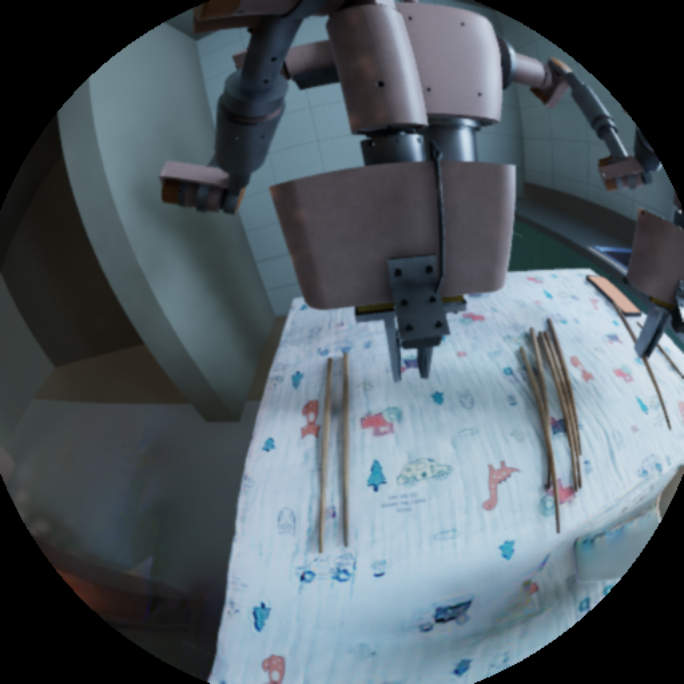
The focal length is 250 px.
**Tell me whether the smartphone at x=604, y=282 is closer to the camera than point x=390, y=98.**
no

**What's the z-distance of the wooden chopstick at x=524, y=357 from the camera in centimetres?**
around 26.9 centimetres

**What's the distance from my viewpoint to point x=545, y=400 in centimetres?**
around 21.6 centimetres

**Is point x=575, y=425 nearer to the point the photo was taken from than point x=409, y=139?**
no

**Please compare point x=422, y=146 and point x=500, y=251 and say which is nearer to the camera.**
point x=422, y=146

